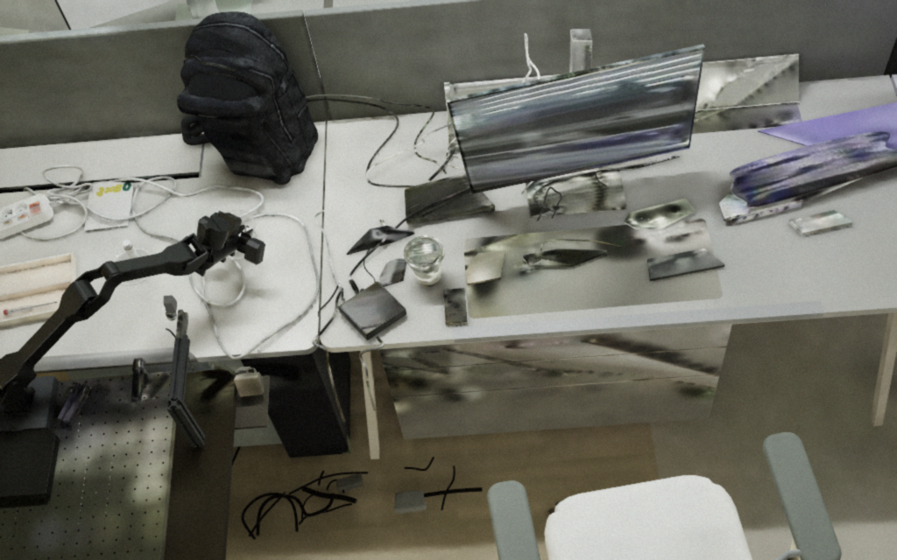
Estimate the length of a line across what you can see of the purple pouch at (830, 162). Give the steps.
Actual span ≈ 43.5 cm
Edges: (731, 191), (886, 147)
Span in the image = √((886 − 731)² + (191 − 147)²) = 161 px
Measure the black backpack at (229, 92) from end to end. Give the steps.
Actual span ≈ 34.2 cm
Edges: (184, 84), (308, 106)
Span in the image = √((308 − 184)² + (106 − 84)²) = 126 px
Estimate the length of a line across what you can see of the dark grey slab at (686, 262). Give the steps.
Actual span ≈ 17.6 cm
Edges: (648, 270), (716, 257)
Span in the image = √((716 − 648)² + (270 − 257)²) = 69 px
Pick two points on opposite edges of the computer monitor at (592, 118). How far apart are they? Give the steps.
Actual span ≈ 61.8 cm
Edges: (454, 131), (695, 110)
Span in the image = √((695 − 454)² + (131 − 110)²) = 242 px
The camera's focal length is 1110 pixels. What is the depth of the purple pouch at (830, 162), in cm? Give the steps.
Distance = focal length × actual span ÷ span in the image = 1110 × 43.5 ÷ 161 = 299.9 cm
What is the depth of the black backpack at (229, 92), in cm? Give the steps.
Distance = focal length × actual span ÷ span in the image = 1110 × 34.2 ÷ 126 = 301.3 cm
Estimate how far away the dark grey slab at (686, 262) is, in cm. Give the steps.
Distance = focal length × actual span ÷ span in the image = 1110 × 17.6 ÷ 69 = 283.1 cm
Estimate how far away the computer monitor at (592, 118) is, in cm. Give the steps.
Distance = focal length × actual span ÷ span in the image = 1110 × 61.8 ÷ 242 = 283.5 cm
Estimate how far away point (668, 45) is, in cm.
301.0
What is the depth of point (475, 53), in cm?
301.0
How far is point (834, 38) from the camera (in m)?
3.009
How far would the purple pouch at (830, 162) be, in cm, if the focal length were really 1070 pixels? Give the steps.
Distance = focal length × actual span ÷ span in the image = 1070 × 43.5 ÷ 161 = 289.1 cm
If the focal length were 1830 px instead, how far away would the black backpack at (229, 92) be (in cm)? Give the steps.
Distance = focal length × actual span ÷ span in the image = 1830 × 34.2 ÷ 126 = 496.7 cm
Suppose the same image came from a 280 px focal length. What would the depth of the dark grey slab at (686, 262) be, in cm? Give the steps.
Distance = focal length × actual span ÷ span in the image = 280 × 17.6 ÷ 69 = 71.4 cm
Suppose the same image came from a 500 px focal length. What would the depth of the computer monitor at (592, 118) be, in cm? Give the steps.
Distance = focal length × actual span ÷ span in the image = 500 × 61.8 ÷ 242 = 127.7 cm
